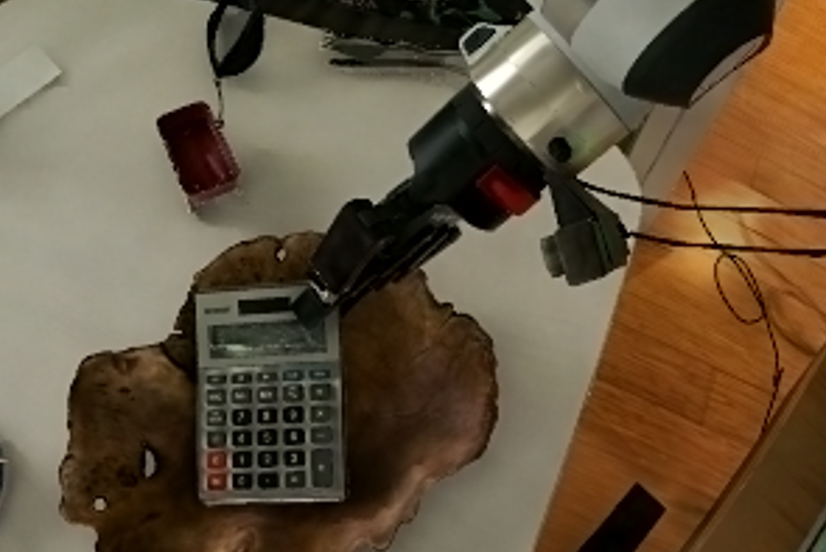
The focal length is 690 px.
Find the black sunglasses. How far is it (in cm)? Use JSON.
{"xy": [253, 40], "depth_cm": 61.2}
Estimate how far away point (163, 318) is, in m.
0.519
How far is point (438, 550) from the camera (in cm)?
47.2
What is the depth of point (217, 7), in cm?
64.5
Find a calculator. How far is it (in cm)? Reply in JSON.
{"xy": [256, 424], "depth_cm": 44.4}
